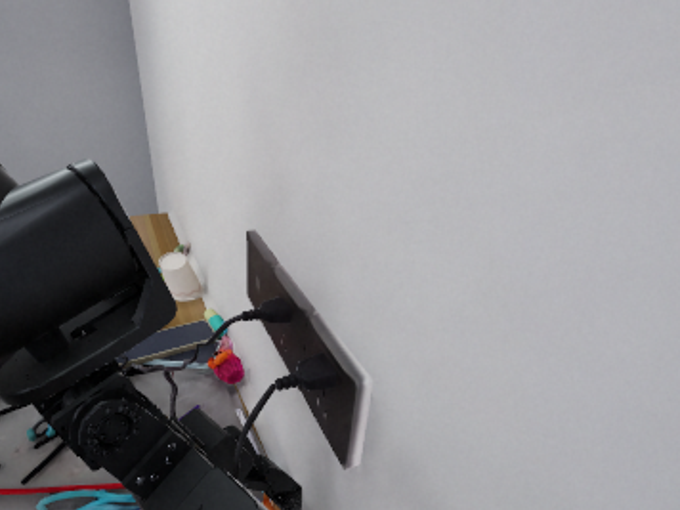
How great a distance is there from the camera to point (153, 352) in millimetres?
649

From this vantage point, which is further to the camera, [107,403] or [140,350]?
[140,350]

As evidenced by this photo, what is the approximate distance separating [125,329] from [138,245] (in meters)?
0.051

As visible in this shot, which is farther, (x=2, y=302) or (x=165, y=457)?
(x=165, y=457)

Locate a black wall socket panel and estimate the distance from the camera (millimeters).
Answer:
(335, 421), 318 millimeters

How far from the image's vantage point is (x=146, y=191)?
1676mm

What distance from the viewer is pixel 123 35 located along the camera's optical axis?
1453mm

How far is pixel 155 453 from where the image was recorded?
239 millimetres

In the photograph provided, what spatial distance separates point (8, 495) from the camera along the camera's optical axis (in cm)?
43.1

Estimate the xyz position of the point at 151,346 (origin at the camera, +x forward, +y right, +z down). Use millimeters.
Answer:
(661, -304, 147)

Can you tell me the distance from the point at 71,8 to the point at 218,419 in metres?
1.434

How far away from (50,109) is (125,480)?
1.594 m

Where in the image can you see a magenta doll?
(232, 369)

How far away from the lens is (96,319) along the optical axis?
0.271m

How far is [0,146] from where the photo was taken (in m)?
1.403

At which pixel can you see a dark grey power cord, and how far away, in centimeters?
(312, 367), 31.0 centimeters

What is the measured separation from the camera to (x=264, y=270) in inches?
17.13

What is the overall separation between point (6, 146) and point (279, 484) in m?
1.591

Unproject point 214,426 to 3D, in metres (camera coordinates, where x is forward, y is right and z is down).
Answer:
(0.323, -0.100, 0.135)

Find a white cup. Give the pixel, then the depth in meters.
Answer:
(178, 270), 0.814 meters

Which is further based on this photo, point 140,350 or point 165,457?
point 140,350
